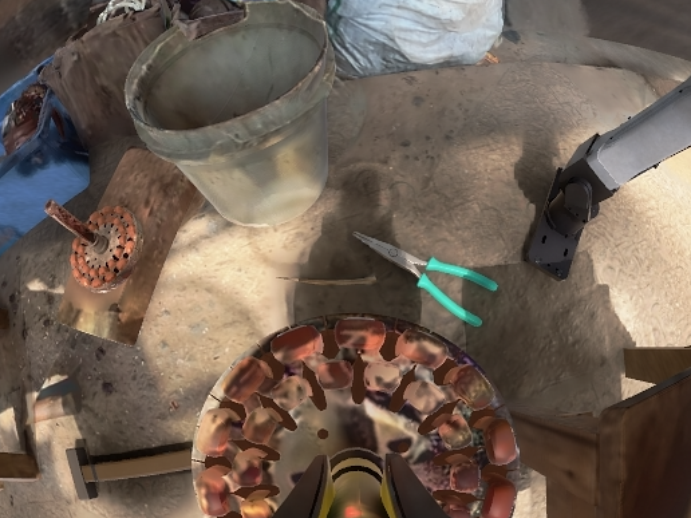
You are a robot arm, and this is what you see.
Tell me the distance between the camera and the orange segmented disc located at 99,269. 384 mm
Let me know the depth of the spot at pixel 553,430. 203 mm
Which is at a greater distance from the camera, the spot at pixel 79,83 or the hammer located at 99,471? The spot at pixel 79,83
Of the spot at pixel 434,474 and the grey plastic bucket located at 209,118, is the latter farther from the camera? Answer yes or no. Yes
